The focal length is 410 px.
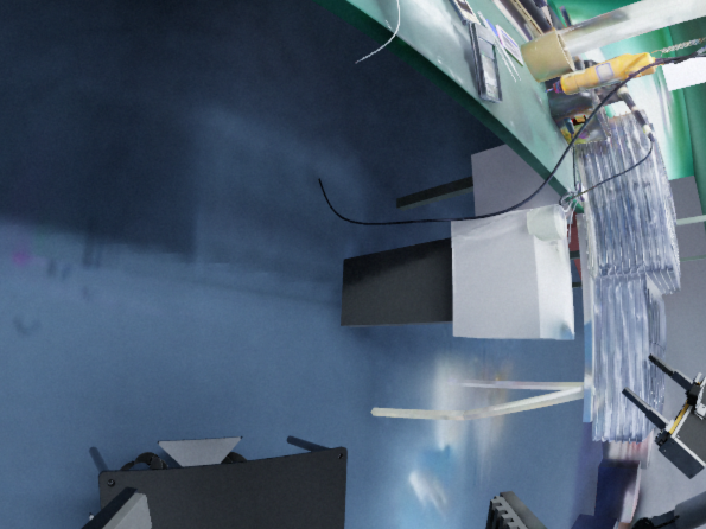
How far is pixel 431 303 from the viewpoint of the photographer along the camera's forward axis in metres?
1.04

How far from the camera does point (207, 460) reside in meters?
0.76

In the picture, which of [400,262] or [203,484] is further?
[400,262]

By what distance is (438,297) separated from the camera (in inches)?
40.58

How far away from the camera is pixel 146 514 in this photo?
0.09m

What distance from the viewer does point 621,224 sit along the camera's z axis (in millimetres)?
769

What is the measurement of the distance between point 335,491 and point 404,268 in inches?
24.23

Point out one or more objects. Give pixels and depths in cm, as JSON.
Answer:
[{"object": "tan tube cup", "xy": [544, 61], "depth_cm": 69.7}, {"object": "phone", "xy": [458, 0], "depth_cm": 50.5}]

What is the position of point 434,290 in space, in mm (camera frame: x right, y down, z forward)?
(211, 65, 1043)

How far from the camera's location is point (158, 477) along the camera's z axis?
529mm

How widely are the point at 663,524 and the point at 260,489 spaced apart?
76.5 centimetres

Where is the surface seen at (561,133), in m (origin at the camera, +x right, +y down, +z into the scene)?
(0.466, -0.293, 0.805)

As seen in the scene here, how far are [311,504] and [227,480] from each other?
203 mm

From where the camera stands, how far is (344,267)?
1.32 metres

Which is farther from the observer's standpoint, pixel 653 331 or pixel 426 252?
pixel 426 252

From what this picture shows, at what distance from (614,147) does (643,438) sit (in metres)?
0.64

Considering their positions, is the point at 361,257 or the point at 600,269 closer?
the point at 600,269

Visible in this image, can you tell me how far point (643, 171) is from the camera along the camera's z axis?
74.0 centimetres
